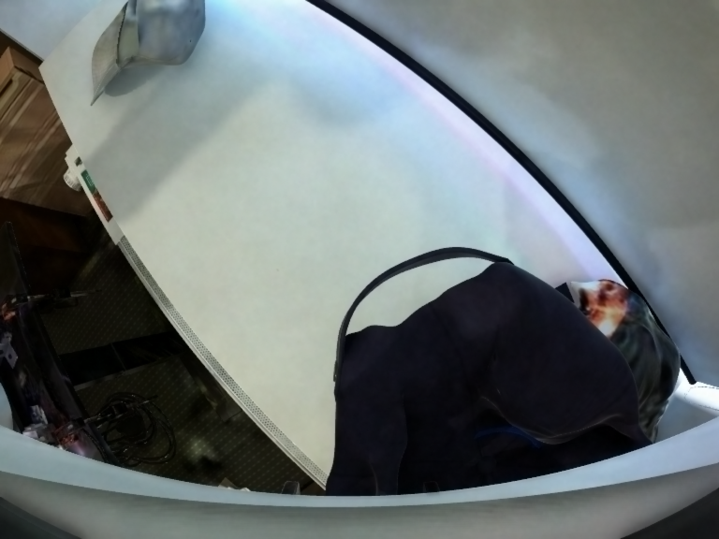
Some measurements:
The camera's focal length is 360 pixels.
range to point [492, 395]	15.9 cm.
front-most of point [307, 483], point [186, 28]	Point [186, 28].
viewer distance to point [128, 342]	79.1 cm.
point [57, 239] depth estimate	104.3 cm.
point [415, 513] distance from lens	1.7 cm.
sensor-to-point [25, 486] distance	1.6 cm.
